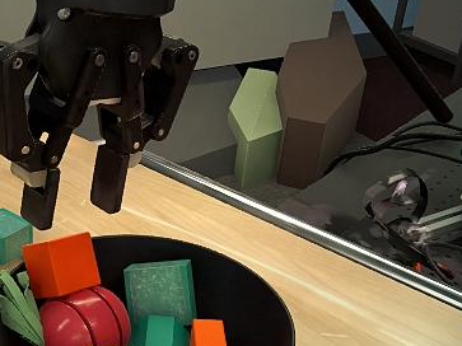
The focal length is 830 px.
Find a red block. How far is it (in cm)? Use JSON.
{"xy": [71, 271], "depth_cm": 48.9}
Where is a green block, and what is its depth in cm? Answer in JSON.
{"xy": [144, 283], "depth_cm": 51.3}
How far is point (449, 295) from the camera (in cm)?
65.5
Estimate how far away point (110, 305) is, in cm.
49.1
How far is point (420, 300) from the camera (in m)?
0.61
